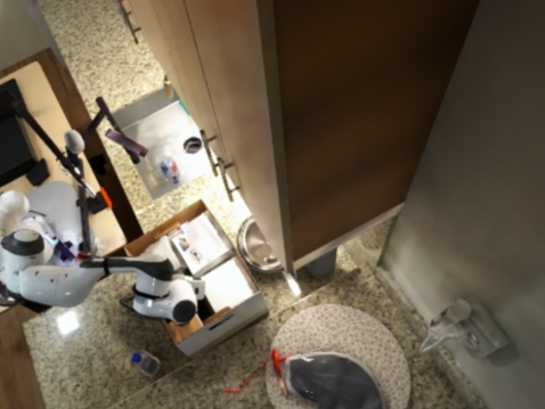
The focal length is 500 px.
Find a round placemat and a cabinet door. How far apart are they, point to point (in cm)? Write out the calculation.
Round placemat: pixel (374, 341), depth: about 157.4 cm
Cabinet door: pixel (220, 8), depth: about 62.8 cm
Gap across the image: about 89.6 cm
Depth gap = 157.4 - 62.8 = 94.6 cm
Total distance = sqrt(gap across the image^2 + depth gap^2) = sqrt(89.6^2 + 94.6^2) = 130.3 cm
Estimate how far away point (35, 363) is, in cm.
185.2
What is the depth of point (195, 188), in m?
2.097
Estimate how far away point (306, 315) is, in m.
1.650
